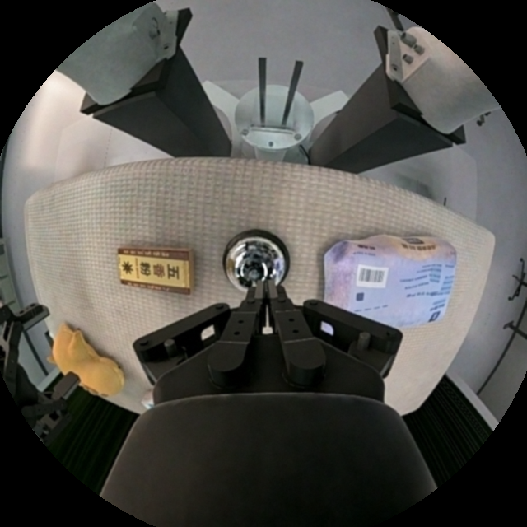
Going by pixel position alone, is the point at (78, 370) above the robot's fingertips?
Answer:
No.
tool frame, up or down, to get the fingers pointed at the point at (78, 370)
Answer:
To aim directly at the point at (78, 370), the end effector must shift, in its own frame, down.
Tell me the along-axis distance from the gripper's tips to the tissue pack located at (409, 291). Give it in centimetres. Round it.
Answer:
Still 4 centimetres.
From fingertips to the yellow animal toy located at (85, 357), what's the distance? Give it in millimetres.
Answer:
413 millimetres, roughly.
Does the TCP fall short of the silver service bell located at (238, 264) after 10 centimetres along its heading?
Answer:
no
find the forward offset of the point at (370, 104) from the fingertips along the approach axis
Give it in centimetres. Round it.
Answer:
Estimated 18 centimetres.
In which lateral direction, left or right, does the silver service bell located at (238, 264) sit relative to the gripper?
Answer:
My answer: left.
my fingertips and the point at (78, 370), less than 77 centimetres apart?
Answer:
yes
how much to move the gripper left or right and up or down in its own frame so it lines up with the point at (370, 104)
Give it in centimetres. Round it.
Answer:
The gripper should go 20 centimetres to the right and 30 centimetres up.
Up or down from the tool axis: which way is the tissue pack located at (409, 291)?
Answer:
It's down.
